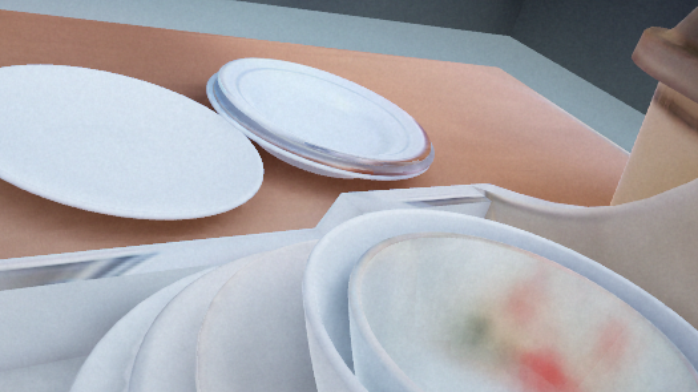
Check: the point at (439, 344) nearer than 120 millimeters to camera?
Answer: nope
I'm wondering how far the point at (601, 390) is from the small white plate at (126, 173). Give it in millimetres.
Answer: Straight line: 268 millimeters.
What distance separates the small white plate at (126, 173) from the camera? Give it in millimetres.
Answer: Approximately 443 millimeters.
hey which is further back, the point at (228, 109) or the point at (156, 192)
Answer: The point at (228, 109), it's more distant.
Camera-wise, the point at (503, 233) or the point at (597, 241), which is closer?
Answer: I'd say the point at (503, 233).
